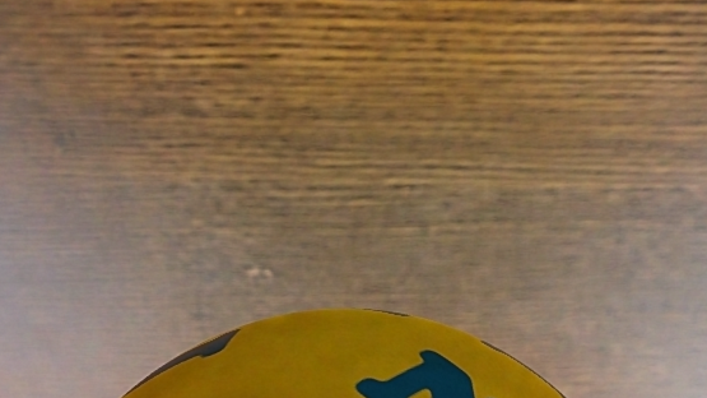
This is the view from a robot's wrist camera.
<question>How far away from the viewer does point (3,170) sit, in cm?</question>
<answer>approx. 20.8 centimetres</answer>
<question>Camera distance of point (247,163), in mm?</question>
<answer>approx. 204 millimetres</answer>
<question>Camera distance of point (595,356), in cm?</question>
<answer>approx. 22.0 centimetres</answer>
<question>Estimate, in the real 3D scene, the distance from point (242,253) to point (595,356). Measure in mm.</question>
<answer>approx. 96 millimetres</answer>
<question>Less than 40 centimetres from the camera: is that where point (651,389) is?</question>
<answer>yes</answer>
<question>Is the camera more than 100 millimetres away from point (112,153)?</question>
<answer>yes</answer>
